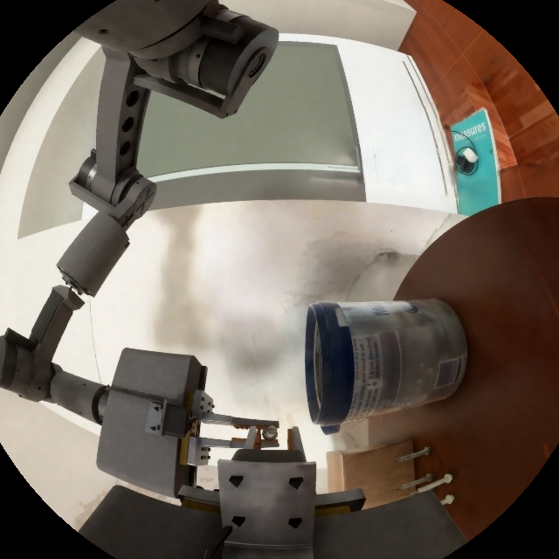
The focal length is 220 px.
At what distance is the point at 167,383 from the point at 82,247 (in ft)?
0.628

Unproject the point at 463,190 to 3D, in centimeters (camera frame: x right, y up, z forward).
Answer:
(95.2, 45.9, 81.2)

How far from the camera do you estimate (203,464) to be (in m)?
0.139

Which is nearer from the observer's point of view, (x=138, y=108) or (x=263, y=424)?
(x=263, y=424)

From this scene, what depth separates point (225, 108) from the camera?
16.0cm

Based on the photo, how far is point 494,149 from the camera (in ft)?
1.746

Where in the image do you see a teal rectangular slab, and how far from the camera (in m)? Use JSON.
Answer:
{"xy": [472, 191], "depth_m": 0.743}

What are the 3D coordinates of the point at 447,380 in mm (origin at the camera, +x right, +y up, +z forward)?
(166, -100, 160)

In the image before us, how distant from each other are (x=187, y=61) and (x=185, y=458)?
320 millimetres

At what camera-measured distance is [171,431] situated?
115 mm

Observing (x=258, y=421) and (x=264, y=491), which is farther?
(x=258, y=421)

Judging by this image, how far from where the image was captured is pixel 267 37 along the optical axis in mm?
107

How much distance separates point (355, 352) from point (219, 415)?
12.4 centimetres

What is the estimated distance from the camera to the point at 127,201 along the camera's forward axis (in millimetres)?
255

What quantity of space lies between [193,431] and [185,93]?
1.018ft

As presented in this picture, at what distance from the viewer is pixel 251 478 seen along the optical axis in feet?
0.142

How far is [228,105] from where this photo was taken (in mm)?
157

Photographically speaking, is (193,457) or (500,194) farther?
(500,194)
